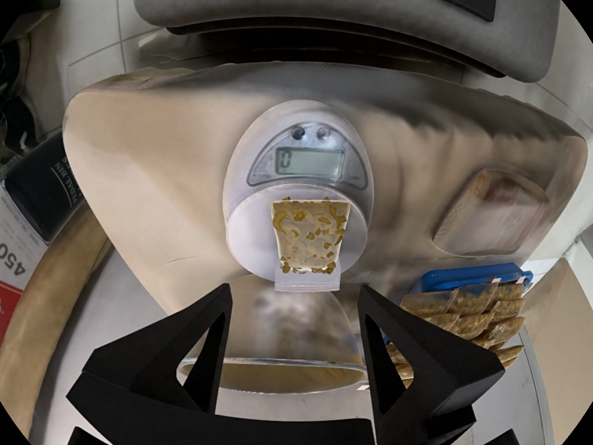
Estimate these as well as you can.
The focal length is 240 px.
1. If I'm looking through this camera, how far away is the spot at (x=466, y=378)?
The spot at (x=466, y=378) sits about 3.7 centimetres away.
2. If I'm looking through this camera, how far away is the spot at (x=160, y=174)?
The spot at (x=160, y=174) sits about 17.1 centimetres away.
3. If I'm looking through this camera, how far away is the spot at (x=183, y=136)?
The spot at (x=183, y=136) sits about 15.0 centimetres away.
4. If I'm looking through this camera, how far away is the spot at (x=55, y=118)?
The spot at (x=55, y=118) sits about 31.6 centimetres away.
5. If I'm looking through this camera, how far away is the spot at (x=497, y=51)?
The spot at (x=497, y=51) sits about 13.3 centimetres away.
